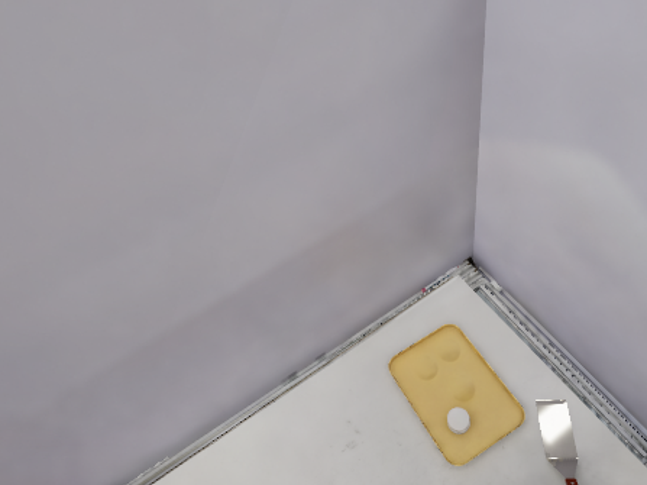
Prompt: Depth estimate for the metal spatula at column 559, row 440, please.
1) 1.16 m 2) 1.77 m
Response: 1

Prompt: From this vantage point, how far off is the yellow tray at column 440, row 361?
1) 1.32 m 2) 0.92 m
Response: 1

Prompt: Is the camera more than 0.3 m away from pixel column 607, row 73?
1) No 2) Yes
Response: 2

Prompt: How long would a straight line from the metal spatula at column 559, row 440 to the yellow tray at column 440, row 361 be?
1) 0.19 m 2) 0.11 m 3) 0.33 m
Response: 3

Prompt: what's the real distance pixel column 267, row 294 to pixel column 594, row 393
1) 0.83 m 2) 0.34 m 3) 0.21 m 4) 0.53 m
Response: 1

Prompt: What distance separates pixel column 628, row 7 from the camera?
1) 1.26 m 2) 0.63 m
Response: 2

